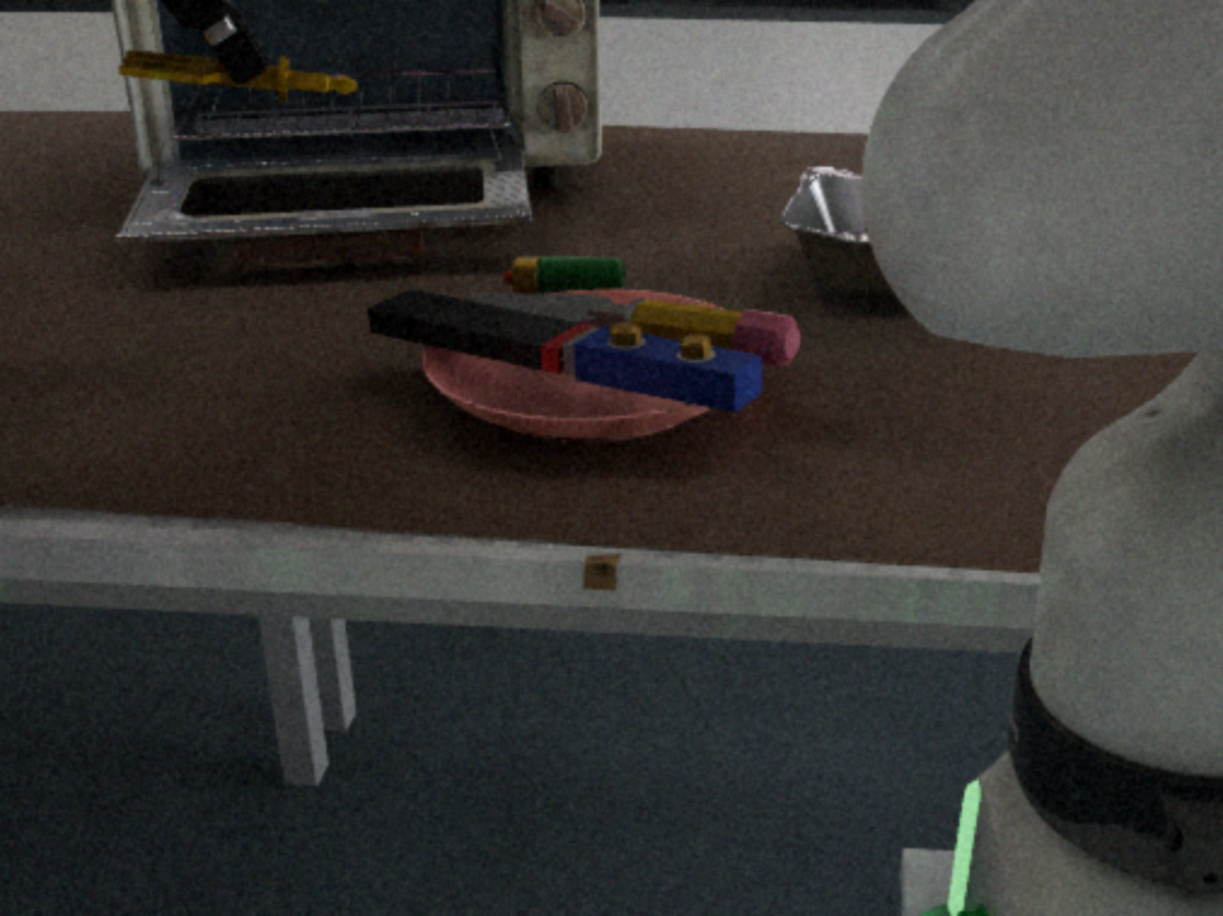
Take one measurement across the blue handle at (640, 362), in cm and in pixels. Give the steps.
Physical size ≈ 10.7 cm
Endpoints: (573, 349), (760, 386)
Apparent size = √((760 - 573)² + (386 - 349)²) = 191 px
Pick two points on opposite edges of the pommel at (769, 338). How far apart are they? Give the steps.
Physical size ≈ 3.6 cm
Endpoints: (735, 334), (799, 343)
Apparent size = √((799 - 735)² + (343 - 334)²) = 65 px
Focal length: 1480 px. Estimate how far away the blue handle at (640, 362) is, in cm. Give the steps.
Distance from the camera = focal length × physical size / apparent size = 1480 × 10.7 / 191 = 82.9 cm
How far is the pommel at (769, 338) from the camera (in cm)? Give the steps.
Distance from the camera = focal length × physical size / apparent size = 1480 × 3.6 / 65 = 82.0 cm
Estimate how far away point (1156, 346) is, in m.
0.453
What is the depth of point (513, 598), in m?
0.716
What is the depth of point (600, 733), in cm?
179.7
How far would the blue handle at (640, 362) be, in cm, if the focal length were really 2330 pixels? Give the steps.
Distance from the camera = focal length × physical size / apparent size = 2330 × 10.7 / 191 = 130.5 cm
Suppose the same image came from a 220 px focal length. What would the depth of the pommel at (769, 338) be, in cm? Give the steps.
Distance from the camera = focal length × physical size / apparent size = 220 × 3.6 / 65 = 12.2 cm
